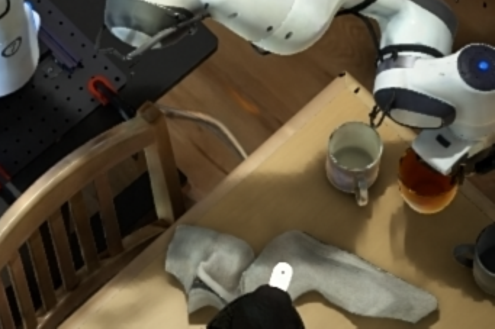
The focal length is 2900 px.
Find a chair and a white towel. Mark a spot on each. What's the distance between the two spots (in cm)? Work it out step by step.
Chair: at (166, 187), depth ≈ 439.2 cm
White towel: at (350, 280), depth ≈ 419.8 cm
Offset across the image ≈ 27.7 cm
Depth offset = 439.2 − 419.8 = 19.4 cm
Total distance = √(offset across the image² + depth offset²) = √(27.7² + 19.4²) = 33.8 cm
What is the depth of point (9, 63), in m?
4.27
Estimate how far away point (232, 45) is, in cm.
526.0
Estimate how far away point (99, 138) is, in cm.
423.5
